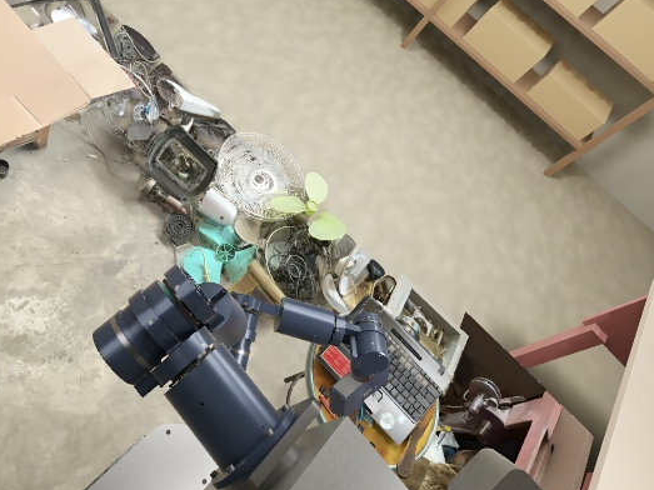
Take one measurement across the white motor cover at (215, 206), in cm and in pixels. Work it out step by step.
Real size ≈ 16.1 cm
Edge pixels: (202, 195), (233, 221)
Size in pixels = sqrt((233 - 202)^2 + (221 - 195)^2) = 40 px
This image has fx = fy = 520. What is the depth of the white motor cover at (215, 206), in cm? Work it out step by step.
Distance = focal length * real size / size in pixels = 520 * 16.1 / 40 = 209.3 cm
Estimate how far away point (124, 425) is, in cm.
158.8
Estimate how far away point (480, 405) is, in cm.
170.2
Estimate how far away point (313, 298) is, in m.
2.01
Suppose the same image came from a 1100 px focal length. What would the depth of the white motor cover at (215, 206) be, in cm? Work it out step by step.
Distance = focal length * real size / size in pixels = 1100 * 16.1 / 40 = 442.8 cm
